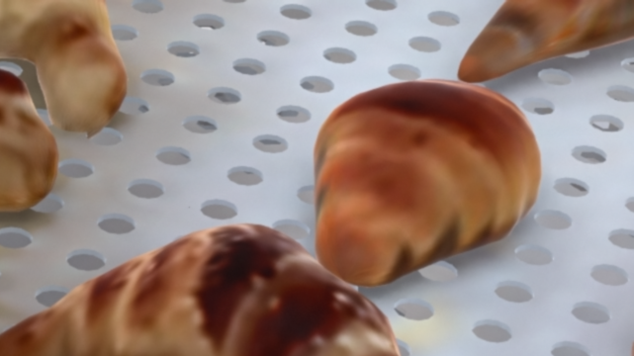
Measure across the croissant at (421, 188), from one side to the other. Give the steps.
True span ≈ 4.1 cm
Edges: (381, 86), (449, 257)
Span in pixels = √((449 - 381)² + (257 - 86)²) = 184 px
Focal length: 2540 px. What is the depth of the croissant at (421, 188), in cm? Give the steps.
Depth = focal length × true span / span in pixels = 2540 × 4.1 / 184 = 56.6 cm
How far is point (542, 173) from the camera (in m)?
0.578
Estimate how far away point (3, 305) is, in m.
0.514
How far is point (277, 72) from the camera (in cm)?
60.9
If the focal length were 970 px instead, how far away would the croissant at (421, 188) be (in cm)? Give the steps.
Depth = focal length × true span / span in pixels = 970 × 4.1 / 184 = 21.6 cm
